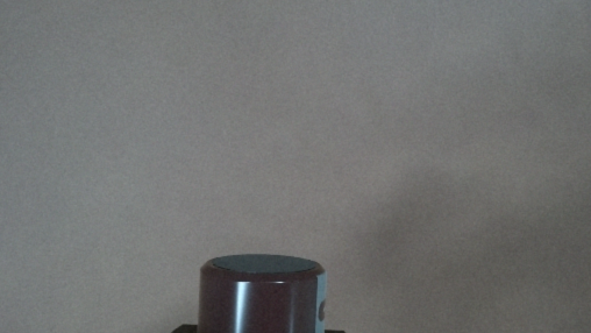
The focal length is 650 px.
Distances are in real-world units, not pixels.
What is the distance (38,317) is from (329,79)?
13.5cm

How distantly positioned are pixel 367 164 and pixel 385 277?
0.042 metres

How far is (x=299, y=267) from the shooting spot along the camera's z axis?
0.493ft

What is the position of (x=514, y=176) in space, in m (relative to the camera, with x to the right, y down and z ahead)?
(0.081, 0.004, 0.236)

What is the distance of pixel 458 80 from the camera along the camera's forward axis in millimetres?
235

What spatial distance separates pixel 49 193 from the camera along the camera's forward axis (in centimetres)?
23.6

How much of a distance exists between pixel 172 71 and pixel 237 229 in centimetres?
6.2

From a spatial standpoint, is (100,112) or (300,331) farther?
(100,112)

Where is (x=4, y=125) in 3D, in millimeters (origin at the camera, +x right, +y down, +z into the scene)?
(-104, -15, 235)

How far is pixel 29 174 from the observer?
0.772ft

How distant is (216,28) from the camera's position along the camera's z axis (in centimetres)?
23.5

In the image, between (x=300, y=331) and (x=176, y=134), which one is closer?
(x=300, y=331)

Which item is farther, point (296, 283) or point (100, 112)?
point (100, 112)

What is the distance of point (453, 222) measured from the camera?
0.236 m

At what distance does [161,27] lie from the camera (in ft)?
0.770

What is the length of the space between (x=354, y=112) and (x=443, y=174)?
40 mm

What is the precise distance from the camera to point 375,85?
0.771 ft

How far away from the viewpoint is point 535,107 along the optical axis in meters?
0.235

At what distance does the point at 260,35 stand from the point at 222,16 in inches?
0.59

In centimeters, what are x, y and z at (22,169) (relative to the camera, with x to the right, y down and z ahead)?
(-9.7, 0.1, 23.5)

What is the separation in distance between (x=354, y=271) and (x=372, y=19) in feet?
0.303
